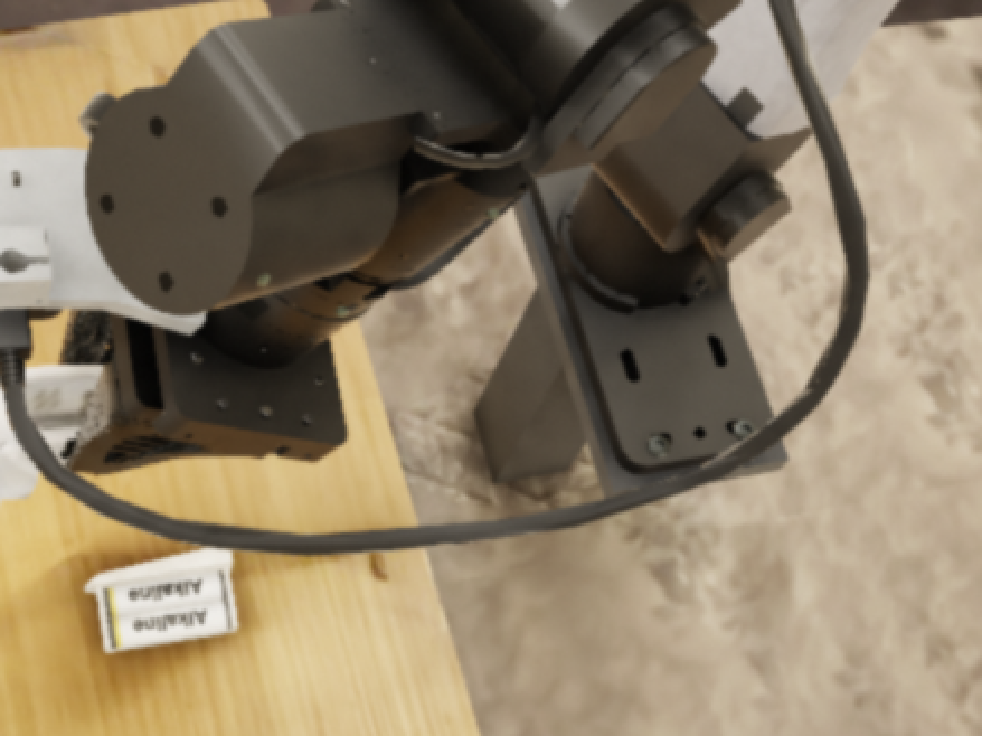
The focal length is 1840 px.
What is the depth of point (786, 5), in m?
0.446
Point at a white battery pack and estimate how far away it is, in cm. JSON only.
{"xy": [206, 607], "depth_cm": 69.3}
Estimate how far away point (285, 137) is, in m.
0.424
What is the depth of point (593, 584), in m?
0.957
